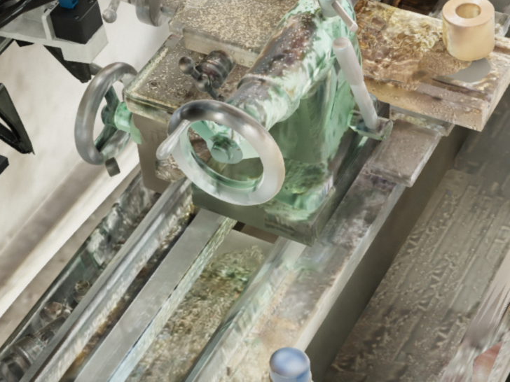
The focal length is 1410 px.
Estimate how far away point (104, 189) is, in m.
2.838
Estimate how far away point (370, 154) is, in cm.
143.7
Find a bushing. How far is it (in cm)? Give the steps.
Pixel: (460, 36)
Opposite edges: (442, 27), (494, 27)
Size in the image = 494 - 442 = 52 px
Physical size ~ 5.2 cm
Depth = focal length * physical size / size in the image = 1410 * 5.2 / 52 = 141.0 cm
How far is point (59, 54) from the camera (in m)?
1.249
